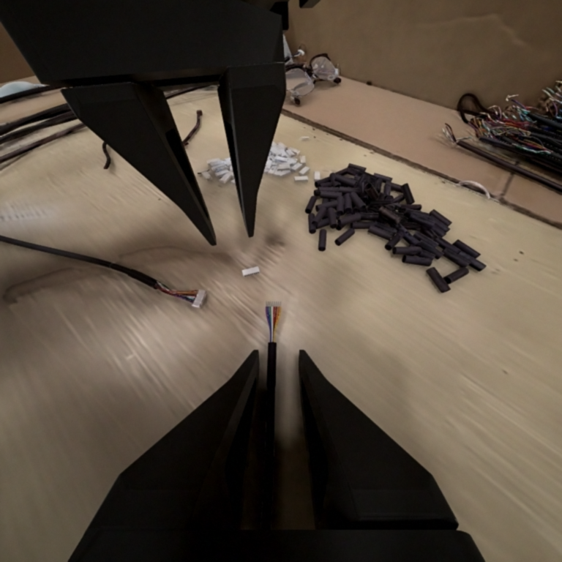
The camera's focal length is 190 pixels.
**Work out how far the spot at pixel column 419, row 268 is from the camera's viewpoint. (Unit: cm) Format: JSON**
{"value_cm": 16.0}

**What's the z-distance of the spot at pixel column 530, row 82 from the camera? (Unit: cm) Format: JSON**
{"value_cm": 23.9}

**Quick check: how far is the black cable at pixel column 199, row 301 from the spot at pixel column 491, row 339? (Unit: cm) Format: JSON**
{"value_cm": 20.6}

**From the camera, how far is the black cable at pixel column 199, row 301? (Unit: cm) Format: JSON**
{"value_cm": 14.0}

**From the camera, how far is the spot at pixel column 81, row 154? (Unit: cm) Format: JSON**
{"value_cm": 23.7}

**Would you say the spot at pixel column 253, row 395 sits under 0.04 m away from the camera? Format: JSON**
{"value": false}

